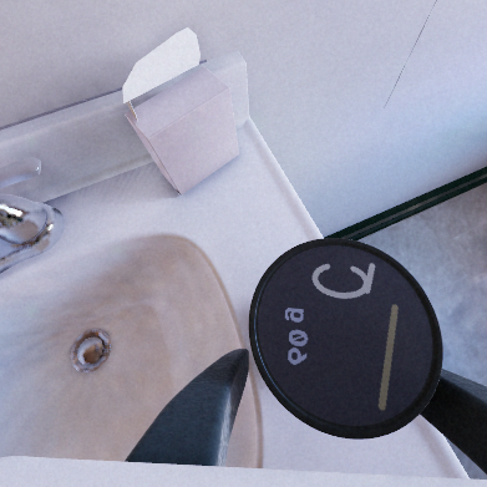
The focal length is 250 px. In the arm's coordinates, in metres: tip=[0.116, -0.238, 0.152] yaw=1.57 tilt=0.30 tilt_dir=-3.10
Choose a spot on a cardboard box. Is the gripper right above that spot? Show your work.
Cardboard box: at (181, 122)
Where the gripper would land: (300, 357)
Error right in the picture ≈ -0.098 m
Error up in the picture ≈ 0.177 m
Picture right, in the arm's axes = (cos(yaw), sin(yaw)) = (cos(1.57), sin(1.57)) = (0.001, 1.000)
Picture up, in the arm's axes = (-sin(yaw), cos(yaw)) = (-1.000, 0.001)
Move = error right × picture right + error up × picture up = -0.098 × (0.001, 1.000) + 0.177 × (-1.000, 0.001) = (-0.177, -0.098) m
New position = tip + move = (0.116, -0.238) + (-0.177, -0.098) = (-0.061, -0.336) m
Distance to move = √((-0.177)² + (-0.098)²) = 0.202 m
Lined up (within 0.02 m)? 0.202 ≥ 0.02, so no
